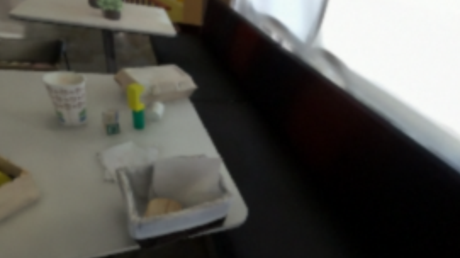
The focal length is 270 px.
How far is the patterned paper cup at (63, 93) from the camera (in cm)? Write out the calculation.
Real size: about 13.2 cm
Opposite edges: (63, 71), (63, 123)
Size in pixels = 123 - 71 = 52 px
Depth = focal length * real size / size in pixels = 270 * 13.2 / 52 = 68.5 cm
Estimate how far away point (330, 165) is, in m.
1.083
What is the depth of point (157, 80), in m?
0.838
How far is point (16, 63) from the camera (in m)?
1.483
